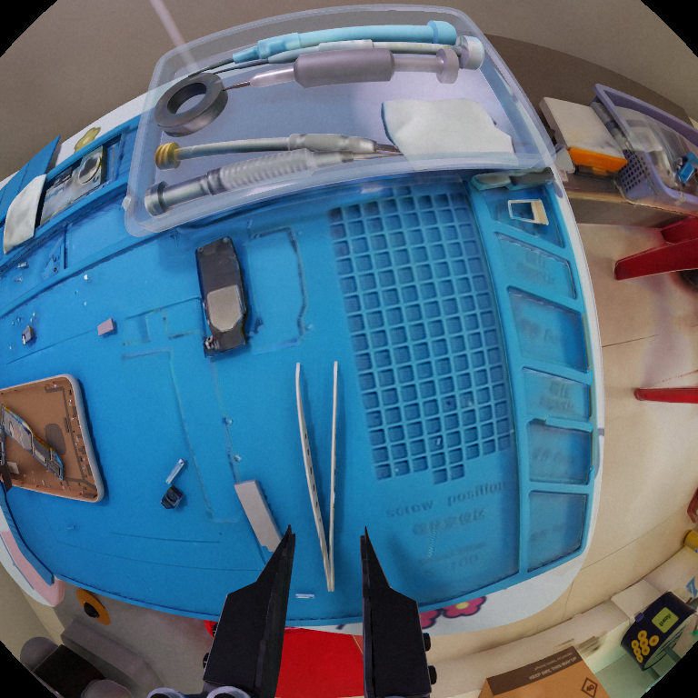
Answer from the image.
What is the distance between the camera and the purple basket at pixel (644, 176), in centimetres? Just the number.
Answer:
30.1
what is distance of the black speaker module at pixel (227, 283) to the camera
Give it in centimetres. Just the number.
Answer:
12.2
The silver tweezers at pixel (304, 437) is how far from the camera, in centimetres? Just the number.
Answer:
11.7
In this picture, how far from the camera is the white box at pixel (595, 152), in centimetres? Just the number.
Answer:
32.7
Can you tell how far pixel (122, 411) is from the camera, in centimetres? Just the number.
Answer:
12.9
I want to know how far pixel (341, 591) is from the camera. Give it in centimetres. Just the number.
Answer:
12.7
